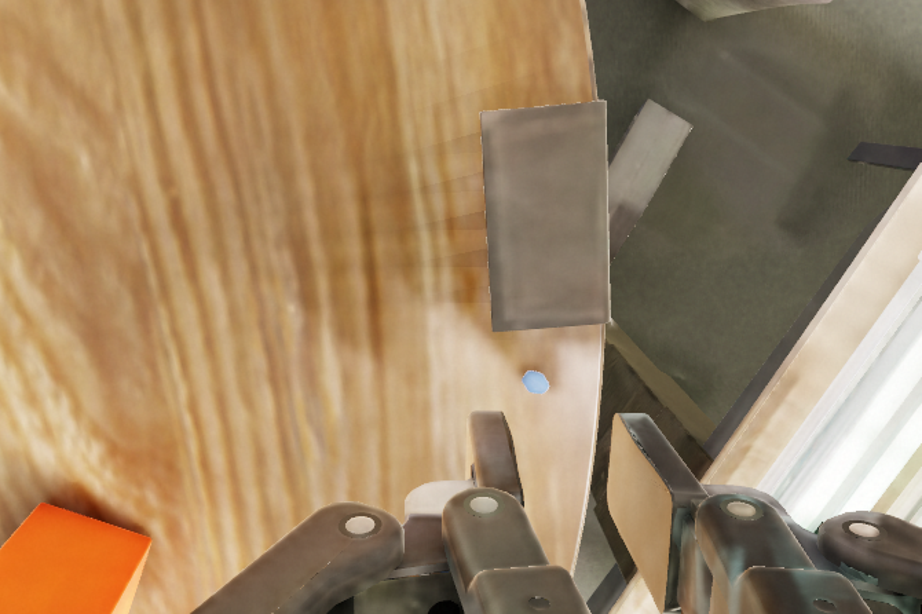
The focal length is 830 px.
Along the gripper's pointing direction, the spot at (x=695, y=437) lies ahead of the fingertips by thirty-seven centimetres.
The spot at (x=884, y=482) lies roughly thirty-six centimetres from the fingertips.
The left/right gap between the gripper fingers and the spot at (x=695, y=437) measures seventeen centimetres to the right.
